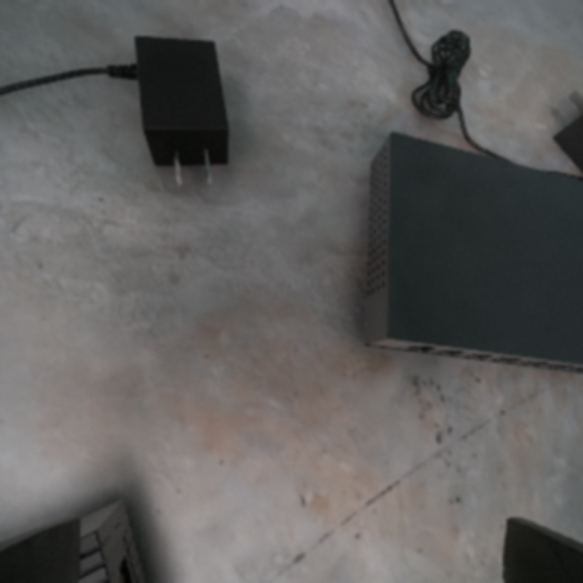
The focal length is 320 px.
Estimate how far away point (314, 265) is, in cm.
15.7
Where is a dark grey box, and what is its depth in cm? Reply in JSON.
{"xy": [450, 217], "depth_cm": 14.8}
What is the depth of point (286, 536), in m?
0.12
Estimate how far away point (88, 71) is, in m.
0.14
